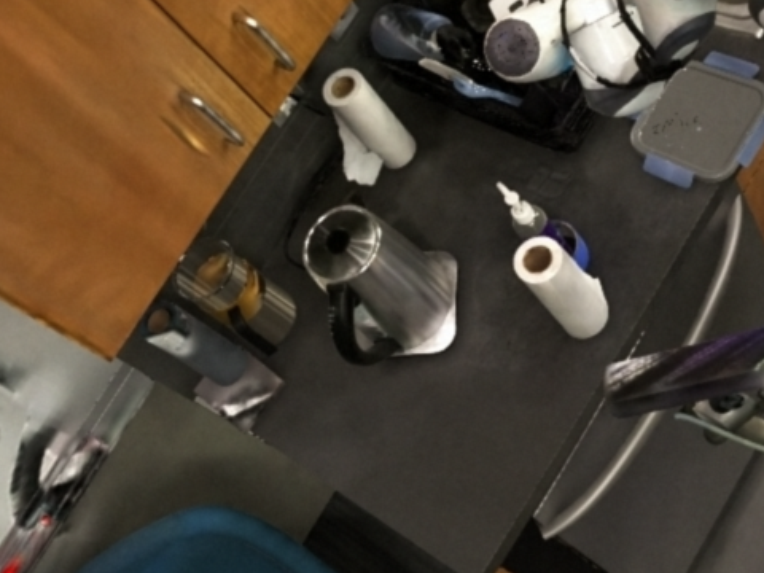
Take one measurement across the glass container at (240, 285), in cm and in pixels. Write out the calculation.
Real span: about 9.6 cm
Edge pixels: (217, 319), (254, 267)
Apparent span = sqrt((254 - 217)^2 + (319 - 267)^2) = 64 px
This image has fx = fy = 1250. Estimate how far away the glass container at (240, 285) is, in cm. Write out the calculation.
Depth = focal length * real span / apparent span = 1250 * 9.6 / 64 = 187.5 cm
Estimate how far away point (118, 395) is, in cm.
212.6
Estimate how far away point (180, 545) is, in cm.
202.5
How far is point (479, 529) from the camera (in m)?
1.696
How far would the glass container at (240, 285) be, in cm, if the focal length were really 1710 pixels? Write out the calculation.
Depth = focal length * real span / apparent span = 1710 * 9.6 / 64 = 256.5 cm
